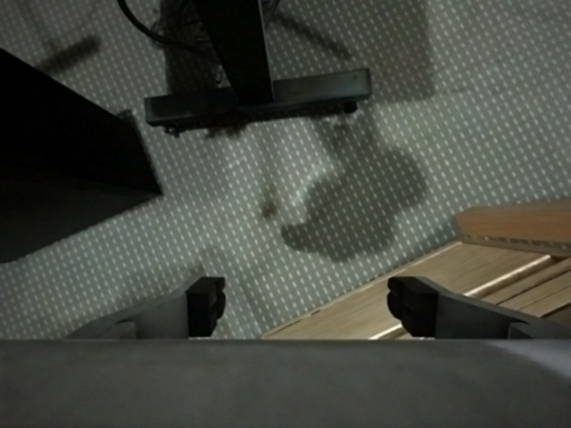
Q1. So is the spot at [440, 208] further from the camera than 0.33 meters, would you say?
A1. Yes.

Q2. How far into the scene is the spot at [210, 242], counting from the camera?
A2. Roughly 0.532 meters.

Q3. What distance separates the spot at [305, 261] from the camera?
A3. Roughly 0.519 meters.

